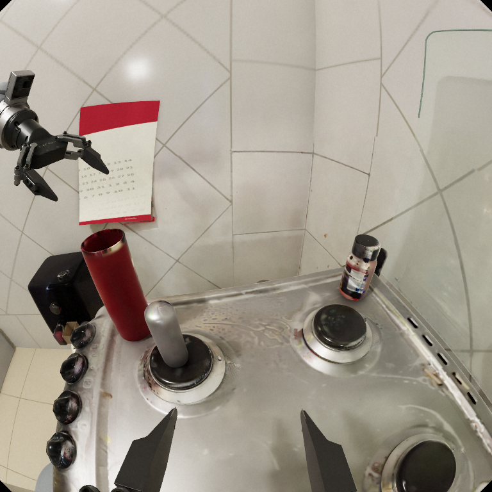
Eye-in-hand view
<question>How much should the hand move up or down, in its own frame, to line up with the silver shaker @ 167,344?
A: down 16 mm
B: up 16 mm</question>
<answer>A</answer>
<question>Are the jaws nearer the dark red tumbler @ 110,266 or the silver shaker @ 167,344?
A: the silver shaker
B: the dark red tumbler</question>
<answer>A</answer>
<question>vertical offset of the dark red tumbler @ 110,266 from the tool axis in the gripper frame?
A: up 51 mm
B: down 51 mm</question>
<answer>A</answer>
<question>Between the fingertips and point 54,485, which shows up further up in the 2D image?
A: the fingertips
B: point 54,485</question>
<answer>A</answer>
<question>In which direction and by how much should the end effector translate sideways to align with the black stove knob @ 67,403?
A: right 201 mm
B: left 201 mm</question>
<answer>B</answer>
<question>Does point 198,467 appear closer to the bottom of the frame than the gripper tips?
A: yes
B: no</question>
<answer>A</answer>
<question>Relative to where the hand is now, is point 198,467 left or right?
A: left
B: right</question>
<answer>A</answer>
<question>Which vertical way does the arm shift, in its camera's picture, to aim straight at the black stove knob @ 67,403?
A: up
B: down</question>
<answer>B</answer>
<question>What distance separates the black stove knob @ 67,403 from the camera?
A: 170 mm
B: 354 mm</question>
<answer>A</answer>
